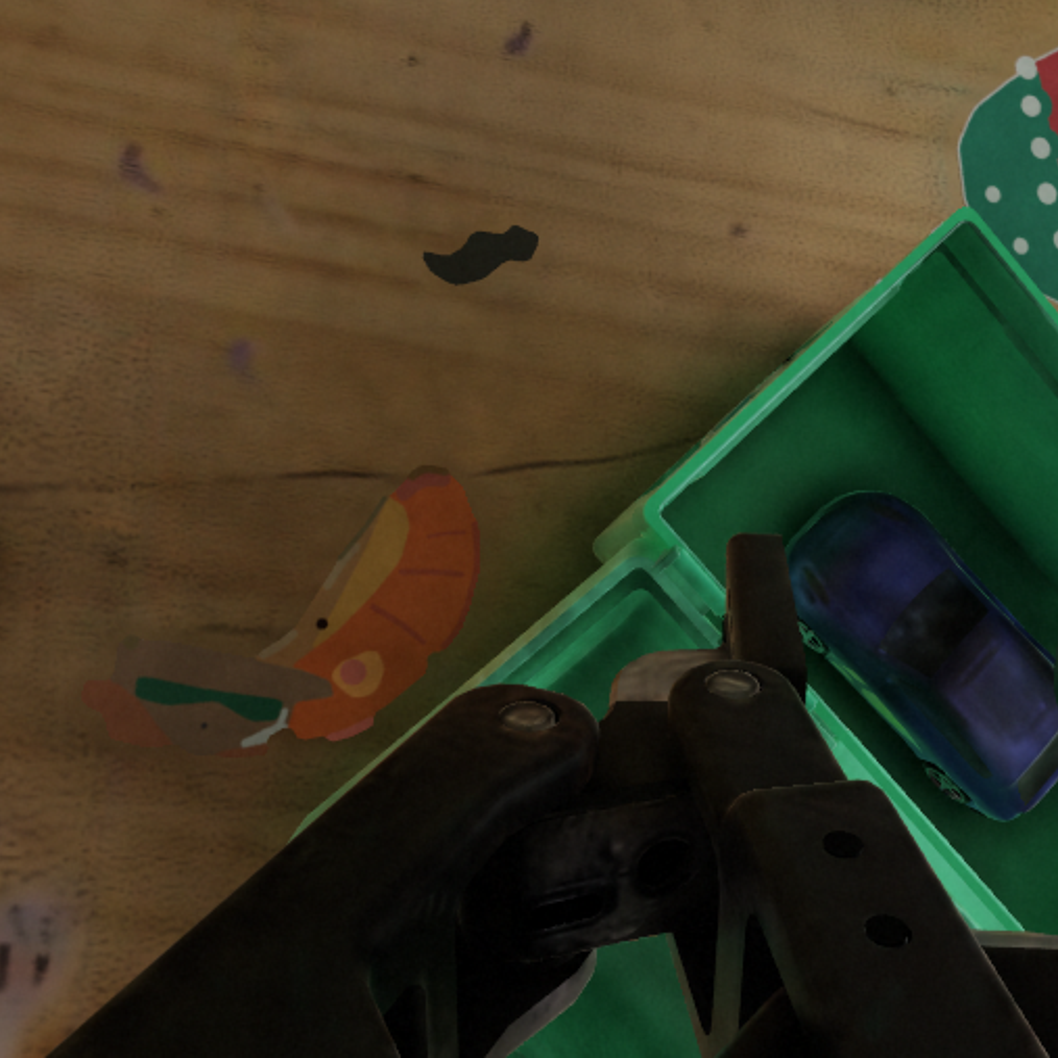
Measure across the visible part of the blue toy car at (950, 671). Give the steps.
True span ~ 6.9 cm
Edge pixels: (809, 519), (1054, 784)
Apparent span = sqrt((1054 - 809)**2 + (784 - 519)**2) = 361 px
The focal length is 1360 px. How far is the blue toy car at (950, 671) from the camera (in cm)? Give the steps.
Depth = focal length * true span / apparent span = 1360 * 6.9 / 361 = 26.0 cm
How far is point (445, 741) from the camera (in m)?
0.112
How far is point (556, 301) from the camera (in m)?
0.262
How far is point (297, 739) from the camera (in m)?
0.238
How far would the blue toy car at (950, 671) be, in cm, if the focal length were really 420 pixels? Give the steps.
Depth = focal length * true span / apparent span = 420 * 6.9 / 361 = 8.0 cm
